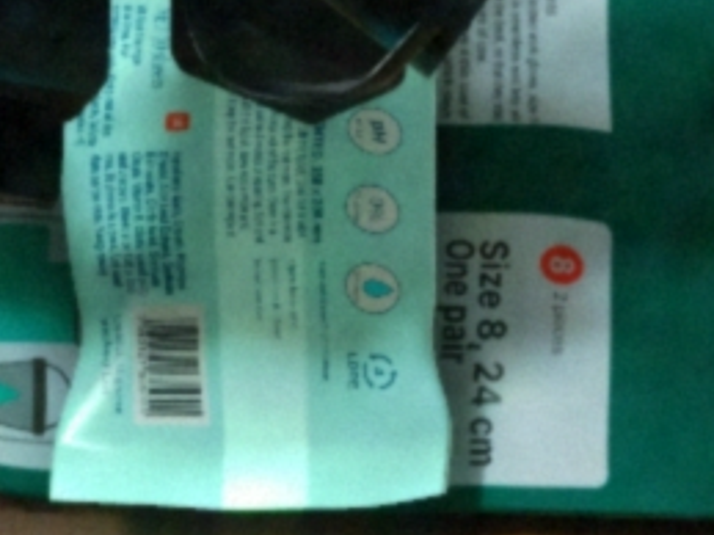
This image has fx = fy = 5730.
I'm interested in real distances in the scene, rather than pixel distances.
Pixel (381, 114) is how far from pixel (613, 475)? about 8.7cm
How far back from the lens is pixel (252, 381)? about 114.1cm
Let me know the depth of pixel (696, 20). about 119.7cm
